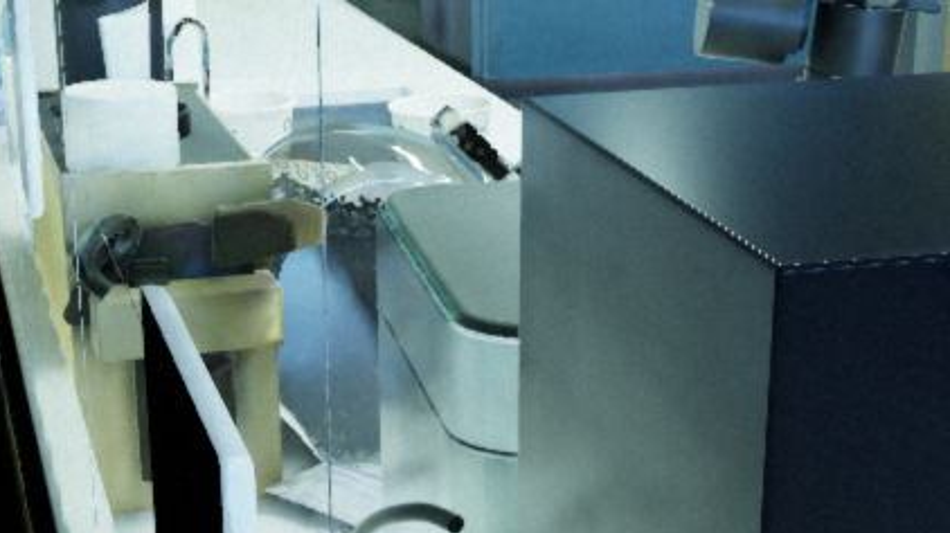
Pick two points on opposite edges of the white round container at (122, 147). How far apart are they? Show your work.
Real span ≈ 2.7 cm
Opposite edges: (120, 119), (123, 168)
Span in the image = √((123 - 120)² + (168 - 119)²) = 49 px
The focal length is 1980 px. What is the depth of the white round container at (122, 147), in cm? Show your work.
Depth = focal length · real span / span in the image = 1980 · 2.7 / 49 = 109.1 cm
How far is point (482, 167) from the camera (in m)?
1.178
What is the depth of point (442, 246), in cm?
86.3
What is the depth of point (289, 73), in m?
2.471
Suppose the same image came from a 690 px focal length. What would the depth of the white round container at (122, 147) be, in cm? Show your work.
Depth = focal length · real span / span in the image = 690 · 2.7 / 49 = 38.0 cm
